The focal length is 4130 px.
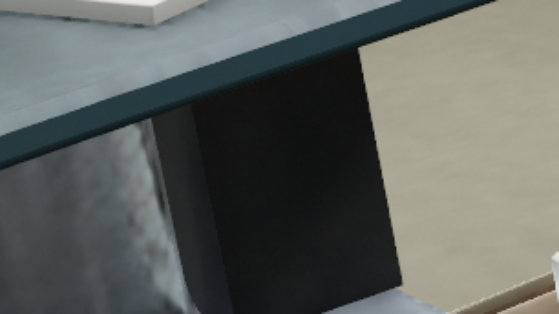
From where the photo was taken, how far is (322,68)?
3074mm

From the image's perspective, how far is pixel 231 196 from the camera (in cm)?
306.4

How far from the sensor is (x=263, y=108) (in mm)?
3061

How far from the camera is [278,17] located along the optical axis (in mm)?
2134

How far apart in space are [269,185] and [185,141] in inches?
2.78

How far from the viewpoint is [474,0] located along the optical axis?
216.5 cm

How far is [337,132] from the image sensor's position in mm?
3091

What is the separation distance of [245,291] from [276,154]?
10.6 cm

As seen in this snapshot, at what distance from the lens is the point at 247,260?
3.081 meters

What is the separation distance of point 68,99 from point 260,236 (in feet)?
3.352

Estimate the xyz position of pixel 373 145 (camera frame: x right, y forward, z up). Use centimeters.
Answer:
(7.1, 310.6, 0.9)

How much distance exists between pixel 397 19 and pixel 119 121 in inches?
6.47

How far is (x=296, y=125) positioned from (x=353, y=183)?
0.068m

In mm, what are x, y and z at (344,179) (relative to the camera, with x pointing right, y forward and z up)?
(49, 3102, -17)

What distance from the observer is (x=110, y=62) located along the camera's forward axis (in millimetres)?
2112

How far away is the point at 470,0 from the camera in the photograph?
2.163m

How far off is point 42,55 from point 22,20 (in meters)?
0.075

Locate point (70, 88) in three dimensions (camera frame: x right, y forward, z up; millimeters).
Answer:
(-105, 2082, 35)
